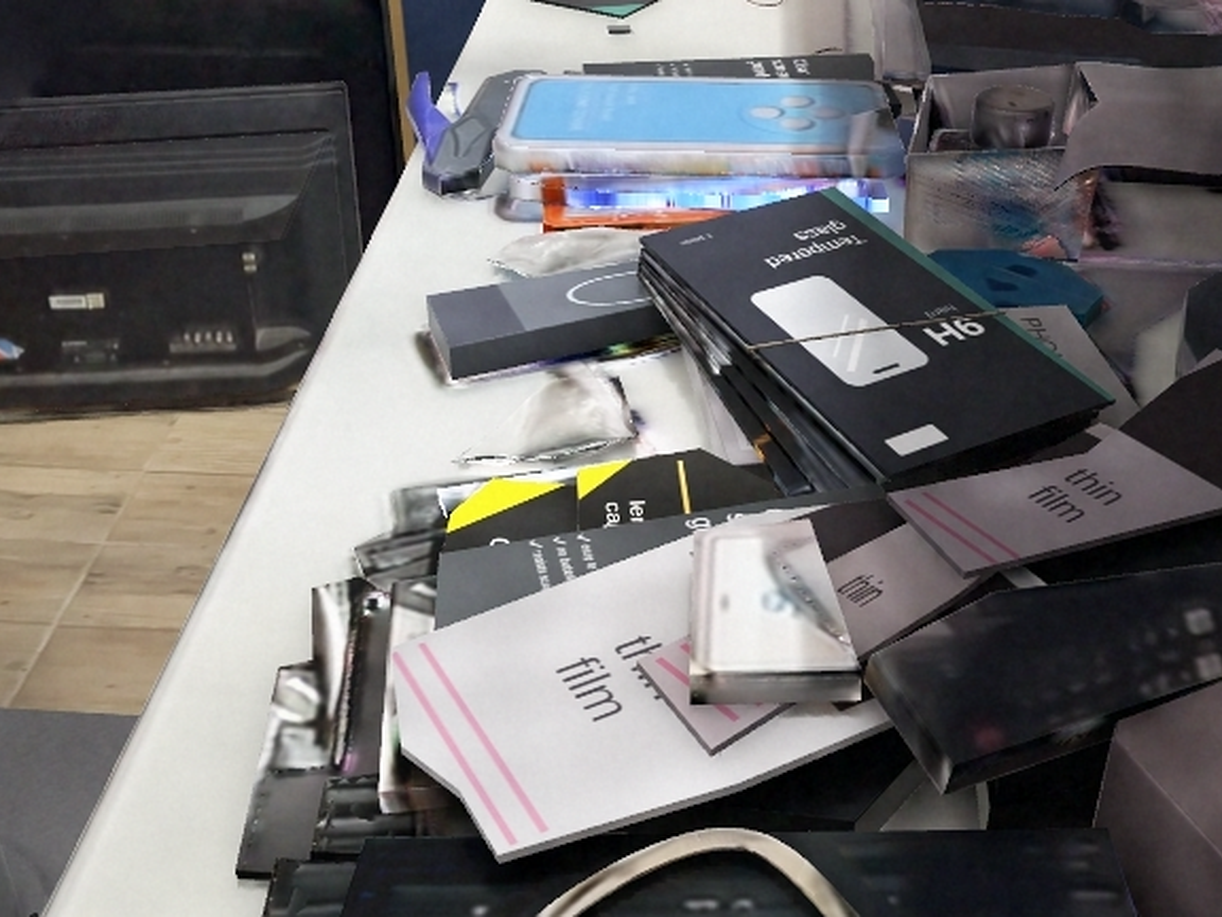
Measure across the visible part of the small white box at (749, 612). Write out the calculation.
Real size ≈ 4.1 cm
Edges: (691, 614), (839, 610)
Size in the image = √((839 - 691)² + (614 - 610)²) = 148 px
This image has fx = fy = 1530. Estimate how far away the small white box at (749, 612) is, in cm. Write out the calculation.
Depth = focal length · real size / size in the image = 1530 · 4.1 / 148 = 42.4 cm
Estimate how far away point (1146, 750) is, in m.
0.391
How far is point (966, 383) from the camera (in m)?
0.562
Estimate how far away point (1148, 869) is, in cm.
39.1
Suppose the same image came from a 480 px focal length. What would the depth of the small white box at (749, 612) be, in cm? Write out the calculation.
Depth = focal length · real size / size in the image = 480 · 4.1 / 148 = 13.3 cm
